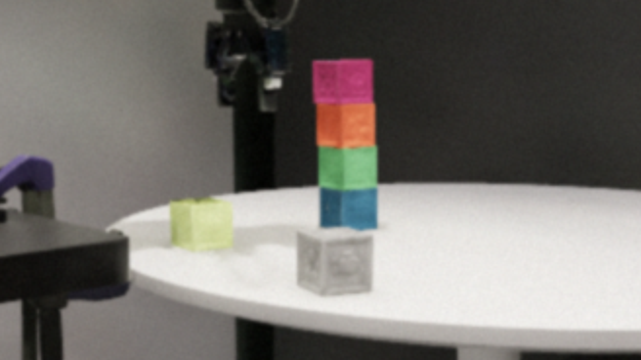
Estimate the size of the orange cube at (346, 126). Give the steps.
Real size ~ 7.4 cm
Edge pixels: (316, 126), (374, 126)
Size in pixels = 374 - 316 = 58 px
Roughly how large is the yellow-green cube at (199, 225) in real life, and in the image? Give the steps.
Real size ~ 7.5 cm
Edge pixels: (170, 225), (232, 225)
Size in pixels = 232 - 170 = 62 px
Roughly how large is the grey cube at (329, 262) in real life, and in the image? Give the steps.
Real size ~ 7.4 cm
Edge pixels: (297, 262), (373, 262)
Size in pixels = 373 - 297 = 76 px
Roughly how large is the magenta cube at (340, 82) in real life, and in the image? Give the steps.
Real size ~ 7.6 cm
Edge pixels: (312, 82), (373, 82)
Size in pixels = 373 - 312 = 61 px
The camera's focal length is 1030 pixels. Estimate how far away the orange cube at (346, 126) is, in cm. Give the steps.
Distance = focal length * real size / size in pixels = 1030 * 7.4 / 58 = 131.4 cm
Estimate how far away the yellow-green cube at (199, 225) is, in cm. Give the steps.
Distance = focal length * real size / size in pixels = 1030 * 7.5 / 62 = 124.6 cm
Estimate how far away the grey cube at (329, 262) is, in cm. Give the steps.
Distance = focal length * real size / size in pixels = 1030 * 7.4 / 76 = 100.3 cm
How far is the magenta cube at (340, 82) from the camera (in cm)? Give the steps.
Distance = focal length * real size / size in pixels = 1030 * 7.6 / 61 = 128.3 cm
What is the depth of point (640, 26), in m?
1.827
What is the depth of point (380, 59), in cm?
231.2
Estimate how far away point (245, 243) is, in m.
1.234
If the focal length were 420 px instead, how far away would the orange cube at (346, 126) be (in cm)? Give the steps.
Distance = focal length * real size / size in pixels = 420 * 7.4 / 58 = 53.6 cm
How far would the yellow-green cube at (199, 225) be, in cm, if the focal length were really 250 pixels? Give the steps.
Distance = focal length * real size / size in pixels = 250 * 7.5 / 62 = 30.2 cm
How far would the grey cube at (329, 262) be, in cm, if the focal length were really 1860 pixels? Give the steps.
Distance = focal length * real size / size in pixels = 1860 * 7.4 / 76 = 181.1 cm
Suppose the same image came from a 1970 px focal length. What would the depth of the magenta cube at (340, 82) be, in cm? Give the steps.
Distance = focal length * real size / size in pixels = 1970 * 7.6 / 61 = 245.4 cm
